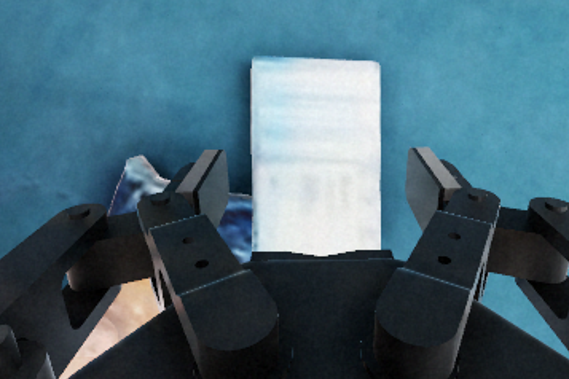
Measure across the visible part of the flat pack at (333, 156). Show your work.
Real span ≈ 5.4 cm
Edges: (252, 156), (380, 156)
Apparent span = 380 - 252 = 128 px
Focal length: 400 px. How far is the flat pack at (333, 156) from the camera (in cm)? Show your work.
Distance = focal length × real span / apparent span = 400 × 5.4 / 128 = 16.9 cm
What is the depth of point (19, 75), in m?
0.183
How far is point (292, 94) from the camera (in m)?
0.168
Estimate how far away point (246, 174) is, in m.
0.184
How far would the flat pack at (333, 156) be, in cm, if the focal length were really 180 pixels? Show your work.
Distance = focal length × real span / apparent span = 180 × 5.4 / 128 = 7.6 cm
